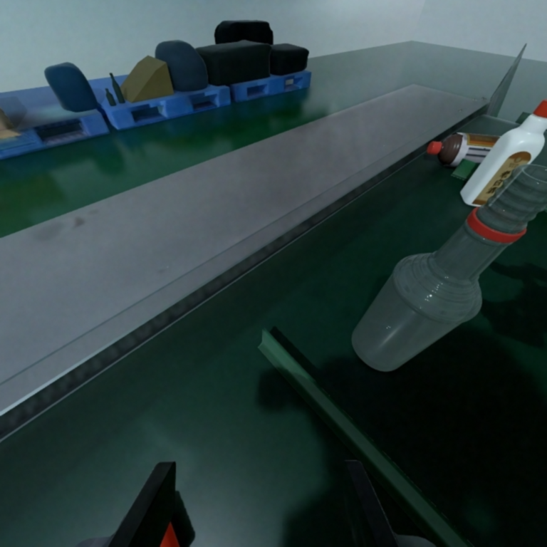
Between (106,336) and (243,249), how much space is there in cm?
20.4

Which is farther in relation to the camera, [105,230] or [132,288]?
[105,230]

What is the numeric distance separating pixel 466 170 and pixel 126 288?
29.70 inches

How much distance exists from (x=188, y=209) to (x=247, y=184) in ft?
0.46

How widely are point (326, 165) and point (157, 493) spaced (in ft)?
2.00

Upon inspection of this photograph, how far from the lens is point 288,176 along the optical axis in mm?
528

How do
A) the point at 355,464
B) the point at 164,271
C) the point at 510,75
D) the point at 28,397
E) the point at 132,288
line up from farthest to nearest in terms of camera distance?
the point at 510,75 > the point at 164,271 > the point at 132,288 > the point at 28,397 > the point at 355,464

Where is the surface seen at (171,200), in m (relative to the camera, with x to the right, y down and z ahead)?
(-0.202, -0.144, 0.465)

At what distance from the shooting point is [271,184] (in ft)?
1.66

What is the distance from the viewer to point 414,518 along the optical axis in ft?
0.67

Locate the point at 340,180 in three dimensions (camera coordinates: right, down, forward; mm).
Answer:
(149, -206, 522)

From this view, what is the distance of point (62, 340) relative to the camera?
280mm

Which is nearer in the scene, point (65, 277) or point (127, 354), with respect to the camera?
point (127, 354)

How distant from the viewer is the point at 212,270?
336 mm

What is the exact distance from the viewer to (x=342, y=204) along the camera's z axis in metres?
0.48

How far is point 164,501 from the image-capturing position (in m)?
0.09

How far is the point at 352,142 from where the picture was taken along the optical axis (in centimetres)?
64.8

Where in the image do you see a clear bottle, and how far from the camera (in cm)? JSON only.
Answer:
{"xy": [418, 320], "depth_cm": 19.1}
